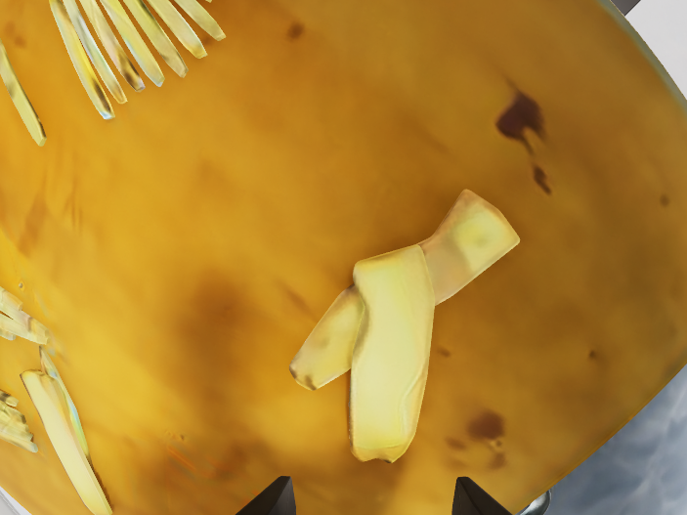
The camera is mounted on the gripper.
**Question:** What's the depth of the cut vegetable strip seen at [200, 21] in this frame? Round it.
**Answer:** 4 inches

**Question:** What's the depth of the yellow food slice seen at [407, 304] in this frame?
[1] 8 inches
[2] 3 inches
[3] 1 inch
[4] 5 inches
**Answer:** 4

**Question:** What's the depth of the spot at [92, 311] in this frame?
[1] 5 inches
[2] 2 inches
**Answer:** 1

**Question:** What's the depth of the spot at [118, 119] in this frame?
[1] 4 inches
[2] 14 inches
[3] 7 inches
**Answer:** 1

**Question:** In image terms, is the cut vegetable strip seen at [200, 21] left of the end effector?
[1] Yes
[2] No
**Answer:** 1

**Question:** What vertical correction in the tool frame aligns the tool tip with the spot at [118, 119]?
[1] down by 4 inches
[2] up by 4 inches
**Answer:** 2

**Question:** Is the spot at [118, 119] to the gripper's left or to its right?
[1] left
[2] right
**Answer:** 1

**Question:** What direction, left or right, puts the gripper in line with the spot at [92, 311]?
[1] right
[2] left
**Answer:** 2

